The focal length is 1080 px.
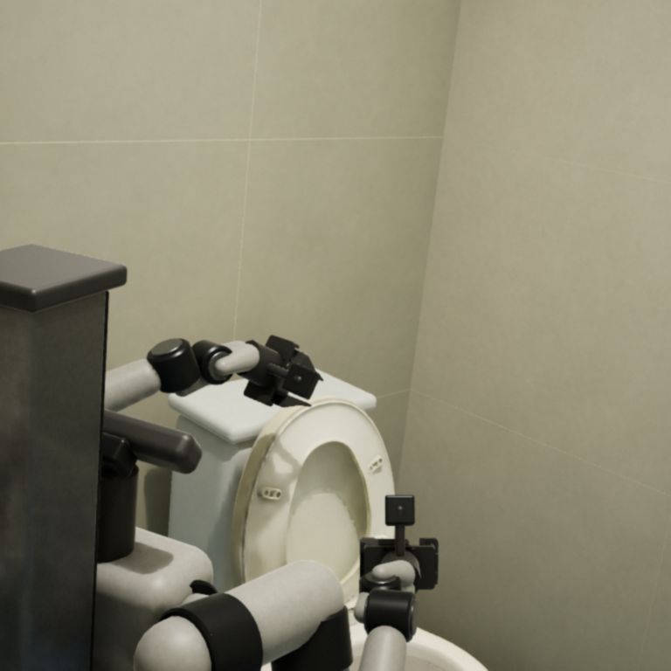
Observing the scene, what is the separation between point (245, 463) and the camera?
180.2 cm

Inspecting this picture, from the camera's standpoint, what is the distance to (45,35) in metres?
1.674

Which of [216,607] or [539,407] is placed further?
[539,407]

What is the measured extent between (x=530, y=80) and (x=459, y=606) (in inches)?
48.20

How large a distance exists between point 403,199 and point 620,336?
55.9 centimetres

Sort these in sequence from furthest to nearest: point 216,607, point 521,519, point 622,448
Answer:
1. point 521,519
2. point 622,448
3. point 216,607

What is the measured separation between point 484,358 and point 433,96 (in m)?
0.587

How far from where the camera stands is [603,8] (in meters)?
2.103

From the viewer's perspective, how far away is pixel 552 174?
7.332ft

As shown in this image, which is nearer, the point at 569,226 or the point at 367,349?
the point at 569,226

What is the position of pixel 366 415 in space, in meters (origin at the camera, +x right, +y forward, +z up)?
(0.055, 1.925, -0.142)

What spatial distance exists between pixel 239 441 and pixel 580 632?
3.226 feet

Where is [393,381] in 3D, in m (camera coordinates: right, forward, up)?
(0.136, 2.540, -0.107)

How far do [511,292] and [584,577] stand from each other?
0.630 m

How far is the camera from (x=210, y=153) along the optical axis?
1.966m

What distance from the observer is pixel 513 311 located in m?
2.352

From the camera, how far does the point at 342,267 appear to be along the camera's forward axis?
230.5 cm

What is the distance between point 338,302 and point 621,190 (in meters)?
0.627

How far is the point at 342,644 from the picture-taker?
1134 millimetres

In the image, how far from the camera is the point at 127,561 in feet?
3.588

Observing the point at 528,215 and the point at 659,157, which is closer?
the point at 659,157

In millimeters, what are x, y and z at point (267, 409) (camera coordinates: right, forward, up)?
(-118, 1896, -129)

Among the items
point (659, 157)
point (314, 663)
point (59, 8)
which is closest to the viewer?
point (314, 663)
